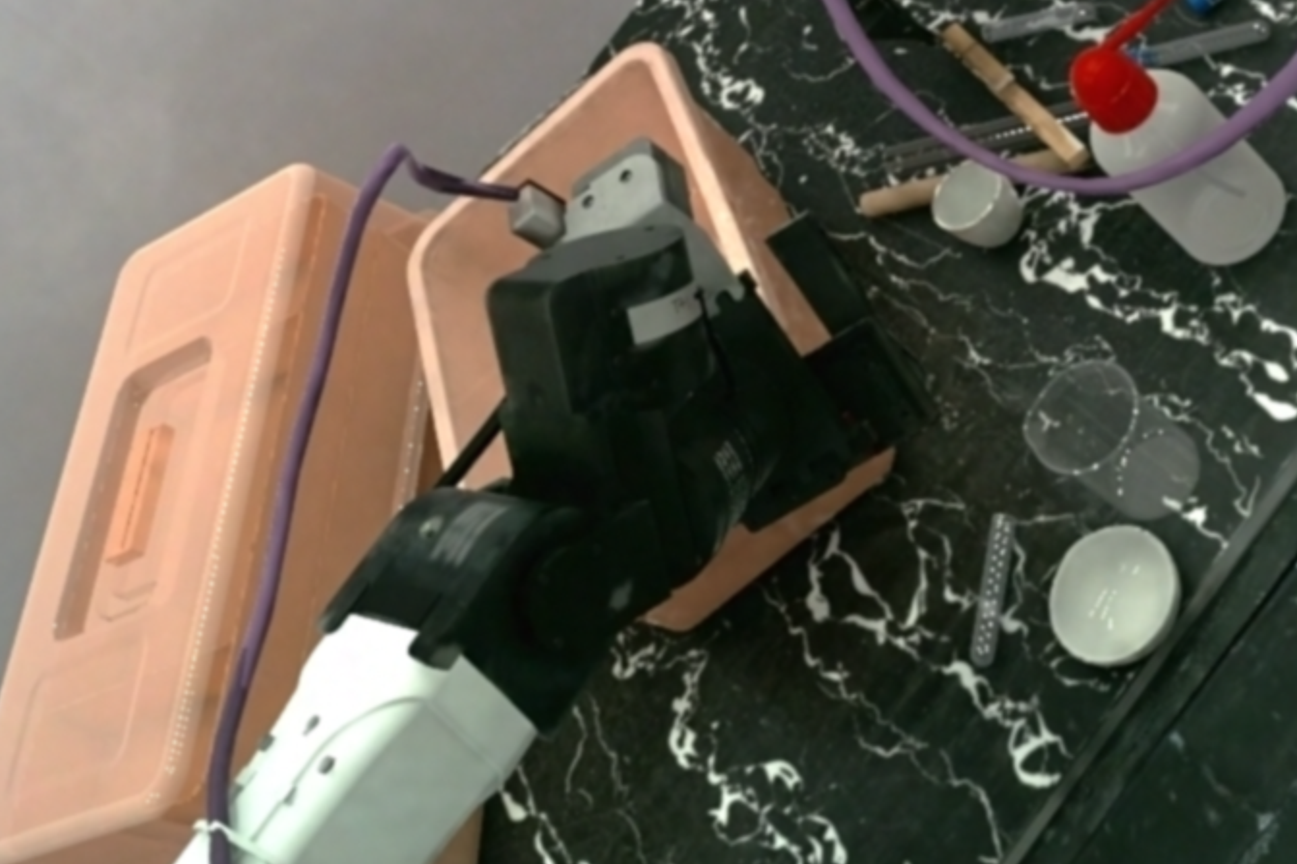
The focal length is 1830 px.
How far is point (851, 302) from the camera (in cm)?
73.7
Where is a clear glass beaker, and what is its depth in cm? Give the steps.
Pixel: (1067, 424)
Opposite edges: (1049, 382), (1177, 510)
Apparent size = sqrt((1177 - 1049)^2 + (510 - 382)^2) = 181 px
True size: about 8.6 cm
Distance from the camera = focal length * true size / apparent size = 1830 * 8.6 / 181 = 87.0 cm
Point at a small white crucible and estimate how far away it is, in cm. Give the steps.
Pixel: (971, 196)
Opposite edges: (937, 186), (1020, 224)
Apparent size = sqrt((1020 - 937)^2 + (224 - 186)^2) = 91 px
True size: about 5.2 cm
Distance from the camera = focal length * true size / apparent size = 1830 * 5.2 / 91 = 104.6 cm
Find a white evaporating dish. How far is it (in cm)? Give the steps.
Pixel: (1096, 617)
Opposite edges: (1115, 526), (1115, 664)
Apparent size = 664 - 526 = 138 px
True size: about 6.7 cm
Distance from the camera = focal length * true size / apparent size = 1830 * 6.7 / 138 = 88.8 cm
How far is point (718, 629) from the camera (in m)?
1.02
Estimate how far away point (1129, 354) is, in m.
0.94
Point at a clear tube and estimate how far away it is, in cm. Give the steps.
Pixel: (994, 596)
Opposite edges: (980, 666), (1005, 514)
Apparent size = sqrt((1005 - 980)^2 + (666 - 514)^2) = 154 px
True size: about 7.7 cm
Distance from the camera = focal length * true size / apparent size = 1830 * 7.7 / 154 = 91.5 cm
